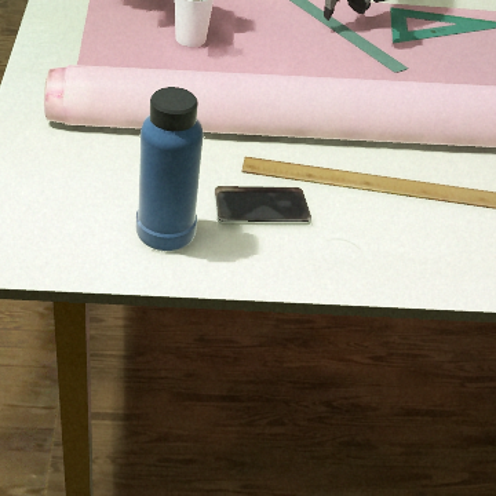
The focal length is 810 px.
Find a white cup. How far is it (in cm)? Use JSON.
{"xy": [196, 18], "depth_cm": 165.7}
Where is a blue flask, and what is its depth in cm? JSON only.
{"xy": [170, 200], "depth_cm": 117.4}
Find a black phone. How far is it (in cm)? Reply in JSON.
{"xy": [255, 201], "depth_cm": 133.6}
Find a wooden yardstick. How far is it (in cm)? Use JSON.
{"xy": [287, 172], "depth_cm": 141.0}
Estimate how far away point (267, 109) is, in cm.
144.3
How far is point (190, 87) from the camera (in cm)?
143.6
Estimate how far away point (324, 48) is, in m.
1.76
